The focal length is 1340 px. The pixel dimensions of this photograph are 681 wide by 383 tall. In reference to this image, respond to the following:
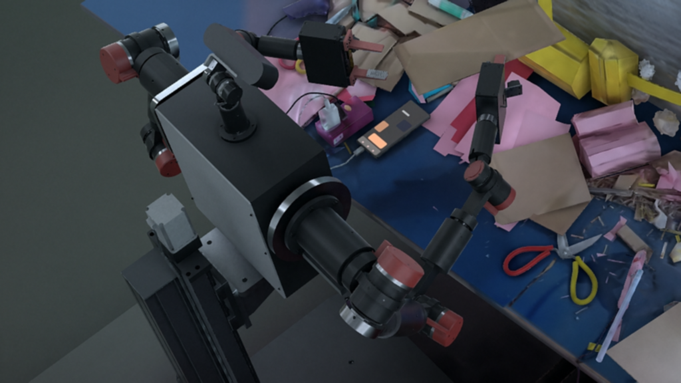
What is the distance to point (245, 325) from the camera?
254.3 centimetres

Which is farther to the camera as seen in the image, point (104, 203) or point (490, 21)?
point (104, 203)

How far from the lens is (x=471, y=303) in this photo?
361.9 cm

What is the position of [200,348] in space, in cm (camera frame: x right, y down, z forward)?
(-26.6, 29.8, 254.1)

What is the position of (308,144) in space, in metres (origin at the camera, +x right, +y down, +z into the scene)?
(-0.053, -0.079, 2.246)

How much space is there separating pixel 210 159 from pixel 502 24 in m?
0.794

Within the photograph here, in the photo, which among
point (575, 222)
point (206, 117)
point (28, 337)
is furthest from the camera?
point (28, 337)

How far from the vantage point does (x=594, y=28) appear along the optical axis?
9.421ft

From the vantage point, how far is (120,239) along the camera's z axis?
155.57 inches

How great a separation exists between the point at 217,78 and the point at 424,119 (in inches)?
33.13

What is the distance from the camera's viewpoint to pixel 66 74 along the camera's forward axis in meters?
4.398

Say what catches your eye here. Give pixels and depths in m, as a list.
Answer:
- phone (371, 139): 2.926 m
- long brown cardboard sheet (475, 34): 2.746 m
- yellow faceted block (620, 78): 2.781 m

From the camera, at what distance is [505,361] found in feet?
11.476

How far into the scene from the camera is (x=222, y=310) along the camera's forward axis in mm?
2461

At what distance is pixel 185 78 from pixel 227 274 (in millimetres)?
372

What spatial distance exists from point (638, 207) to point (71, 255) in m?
1.874

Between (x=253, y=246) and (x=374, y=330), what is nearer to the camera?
(x=374, y=330)

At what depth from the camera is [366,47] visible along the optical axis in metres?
2.699
